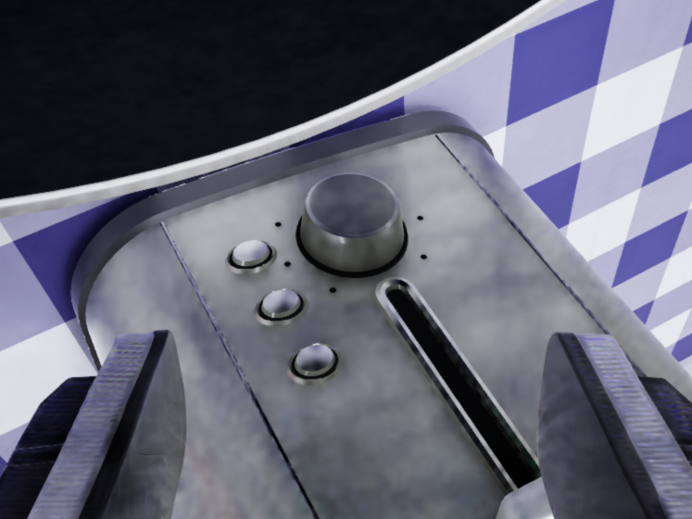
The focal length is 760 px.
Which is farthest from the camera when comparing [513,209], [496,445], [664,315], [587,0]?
[664,315]

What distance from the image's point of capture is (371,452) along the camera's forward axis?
0.557 ft

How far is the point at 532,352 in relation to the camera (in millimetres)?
188

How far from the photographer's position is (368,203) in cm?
20.2

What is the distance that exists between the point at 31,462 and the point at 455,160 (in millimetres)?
178

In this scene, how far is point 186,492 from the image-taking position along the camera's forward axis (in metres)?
0.178

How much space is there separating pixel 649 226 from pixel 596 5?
6.72 inches

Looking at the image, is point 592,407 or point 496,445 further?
point 496,445

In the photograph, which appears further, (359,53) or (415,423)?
(415,423)

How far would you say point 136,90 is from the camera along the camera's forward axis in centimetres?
9.4

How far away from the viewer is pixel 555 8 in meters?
0.257

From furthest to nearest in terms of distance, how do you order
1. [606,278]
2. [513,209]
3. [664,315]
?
[664,315], [606,278], [513,209]

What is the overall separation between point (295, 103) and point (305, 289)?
109 mm

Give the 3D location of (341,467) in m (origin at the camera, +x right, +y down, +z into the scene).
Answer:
(-0.001, 0.046, 0.168)

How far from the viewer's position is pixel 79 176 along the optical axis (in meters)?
0.082

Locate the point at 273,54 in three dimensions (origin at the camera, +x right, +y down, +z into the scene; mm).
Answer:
(-9, -27, 99)

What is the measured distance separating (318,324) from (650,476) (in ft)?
0.420

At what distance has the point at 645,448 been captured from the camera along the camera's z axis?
7.2 centimetres

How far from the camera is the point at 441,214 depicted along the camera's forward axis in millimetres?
218

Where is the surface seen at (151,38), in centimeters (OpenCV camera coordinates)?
(-2.6, -3.0, 10.2)

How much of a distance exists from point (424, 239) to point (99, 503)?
0.507ft
